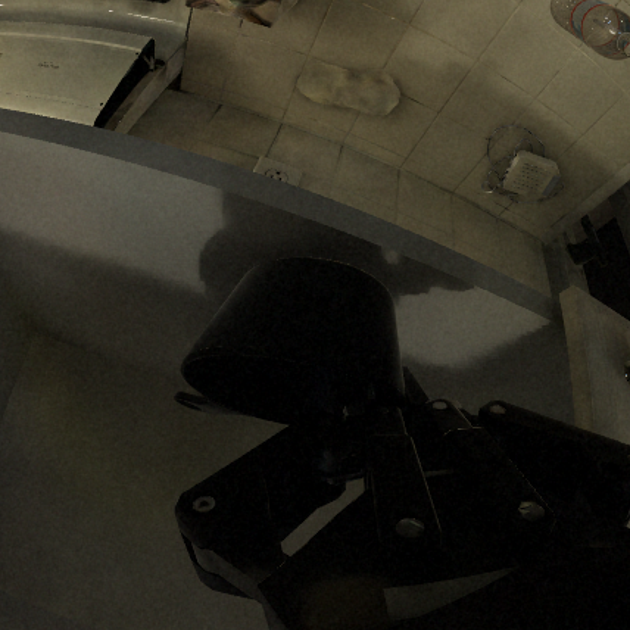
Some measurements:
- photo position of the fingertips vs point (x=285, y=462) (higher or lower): higher
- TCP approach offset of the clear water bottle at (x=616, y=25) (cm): 14.2
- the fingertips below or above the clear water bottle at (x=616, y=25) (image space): below
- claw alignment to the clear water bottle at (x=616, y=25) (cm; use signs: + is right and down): (25.9, -29.1)
